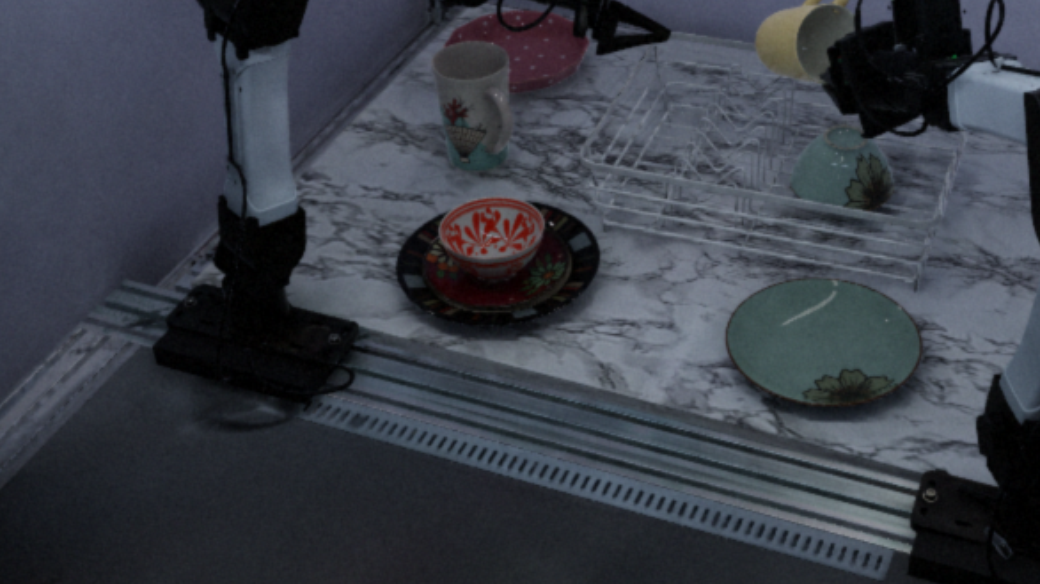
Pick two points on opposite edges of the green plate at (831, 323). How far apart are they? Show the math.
True size ≈ 20.1 cm
Edges: (725, 341), (922, 341)
Apparent size = 922 − 725 = 197 px
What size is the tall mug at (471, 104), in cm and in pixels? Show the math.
True size ≈ 16.0 cm
Edges: (468, 41), (476, 171)
Apparent size = √((476 − 468)² + (171 − 41)²) = 130 px
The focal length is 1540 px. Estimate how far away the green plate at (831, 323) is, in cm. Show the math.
Depth = focal length × true size / apparent size = 1540 × 20.1 / 197 = 157.1 cm
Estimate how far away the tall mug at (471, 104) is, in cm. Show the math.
Depth = focal length × true size / apparent size = 1540 × 16.0 / 130 = 189.5 cm
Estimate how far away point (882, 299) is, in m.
1.633
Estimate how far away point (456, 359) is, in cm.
162.5
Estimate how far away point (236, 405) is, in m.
1.564
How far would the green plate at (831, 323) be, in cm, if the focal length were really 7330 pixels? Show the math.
Depth = focal length × true size / apparent size = 7330 × 20.1 / 197 = 747.9 cm
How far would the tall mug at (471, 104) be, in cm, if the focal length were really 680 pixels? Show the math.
Depth = focal length × true size / apparent size = 680 × 16.0 / 130 = 83.7 cm
